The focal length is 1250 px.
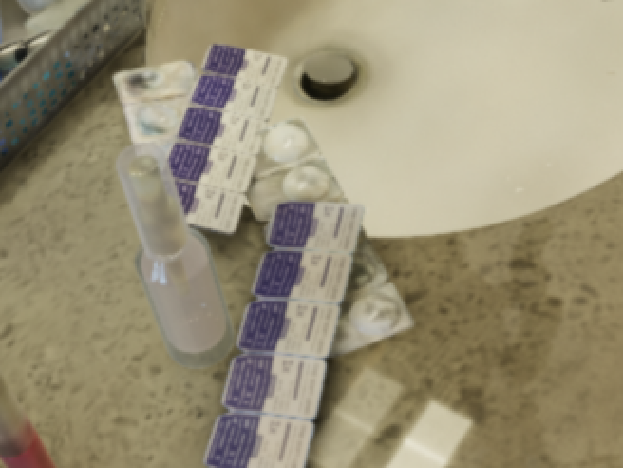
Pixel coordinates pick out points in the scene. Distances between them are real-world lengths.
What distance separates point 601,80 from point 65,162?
1.218ft

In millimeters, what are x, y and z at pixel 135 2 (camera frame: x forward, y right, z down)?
(711, -101, -133)

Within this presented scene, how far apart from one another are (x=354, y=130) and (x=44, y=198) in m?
0.273

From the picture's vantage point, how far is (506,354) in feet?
1.866

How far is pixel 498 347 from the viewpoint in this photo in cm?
57.2

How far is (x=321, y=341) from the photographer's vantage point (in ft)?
1.870

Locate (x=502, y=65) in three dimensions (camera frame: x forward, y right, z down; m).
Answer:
(0.879, 0.135, -0.119)

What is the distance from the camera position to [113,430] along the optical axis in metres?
0.570

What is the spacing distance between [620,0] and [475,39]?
0.344 ft

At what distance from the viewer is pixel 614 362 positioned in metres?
0.559

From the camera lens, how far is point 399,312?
587mm

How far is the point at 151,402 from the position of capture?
22.69 inches

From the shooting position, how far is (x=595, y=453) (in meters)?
0.534

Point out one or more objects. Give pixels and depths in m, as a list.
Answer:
- small clear bottle [194,345]: 0.566 m

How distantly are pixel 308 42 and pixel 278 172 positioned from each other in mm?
304
